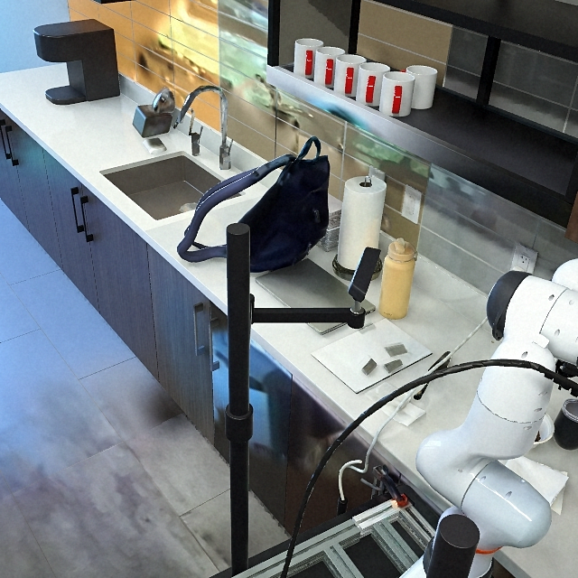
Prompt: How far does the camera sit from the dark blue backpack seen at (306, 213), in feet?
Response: 7.6 feet from the camera.

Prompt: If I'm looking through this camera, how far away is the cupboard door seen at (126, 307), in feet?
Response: Estimated at 10.0 feet.

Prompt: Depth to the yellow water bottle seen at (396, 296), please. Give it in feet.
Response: The yellow water bottle seen at (396, 296) sits about 7.0 feet away.

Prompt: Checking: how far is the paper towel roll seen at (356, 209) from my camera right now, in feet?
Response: About 7.3 feet from the camera.

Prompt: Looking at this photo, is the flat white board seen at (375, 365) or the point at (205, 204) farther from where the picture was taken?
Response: The point at (205, 204) is more distant.

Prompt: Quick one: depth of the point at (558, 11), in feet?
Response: That's 5.1 feet.

